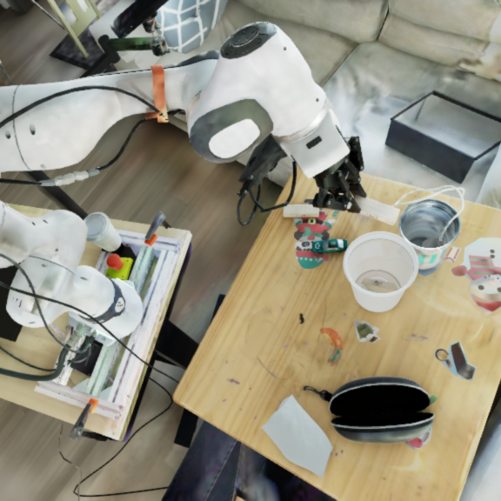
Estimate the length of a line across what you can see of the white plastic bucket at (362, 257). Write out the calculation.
Physical size ≈ 11.5 cm
Edge pixels: (348, 247), (406, 289)
Size in pixels = √((406 − 348)² + (289 − 247)²) = 72 px
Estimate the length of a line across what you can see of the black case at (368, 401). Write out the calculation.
Physical size ≈ 10.2 cm
Edge pixels: (368, 377), (368, 443)
Size in pixels = 443 − 377 = 66 px
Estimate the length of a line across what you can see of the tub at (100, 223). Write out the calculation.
Physical size ≈ 12.8 cm
Edge pixels: (88, 214), (111, 251)
Size in pixels = √((111 − 88)² + (251 − 214)²) = 44 px
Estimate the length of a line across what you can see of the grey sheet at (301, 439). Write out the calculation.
Physical size ≈ 7.9 cm
Edge pixels: (284, 455), (318, 426)
Size in pixels = √((318 − 284)² + (455 − 426)²) = 45 px
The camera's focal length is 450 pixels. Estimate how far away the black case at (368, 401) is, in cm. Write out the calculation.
Distance from the camera = focal length × physical size ÷ size in pixels = 450 × 10.2 ÷ 66 = 69.5 cm
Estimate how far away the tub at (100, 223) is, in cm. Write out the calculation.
Distance from the camera = focal length × physical size ÷ size in pixels = 450 × 12.8 ÷ 44 = 130.9 cm
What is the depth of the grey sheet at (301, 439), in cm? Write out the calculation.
Distance from the camera = focal length × physical size ÷ size in pixels = 450 × 7.9 ÷ 45 = 79.0 cm
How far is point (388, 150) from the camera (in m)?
1.642
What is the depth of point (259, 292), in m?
0.938
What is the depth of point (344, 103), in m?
1.860
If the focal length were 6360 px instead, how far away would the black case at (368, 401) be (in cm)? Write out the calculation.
Distance from the camera = focal length × physical size ÷ size in pixels = 6360 × 10.2 ÷ 66 = 982.9 cm
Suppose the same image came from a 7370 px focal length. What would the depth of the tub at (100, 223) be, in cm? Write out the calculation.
Distance from the camera = focal length × physical size ÷ size in pixels = 7370 × 12.8 ÷ 44 = 2144.0 cm
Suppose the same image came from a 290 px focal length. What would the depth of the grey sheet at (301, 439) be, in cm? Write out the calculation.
Distance from the camera = focal length × physical size ÷ size in pixels = 290 × 7.9 ÷ 45 = 50.9 cm
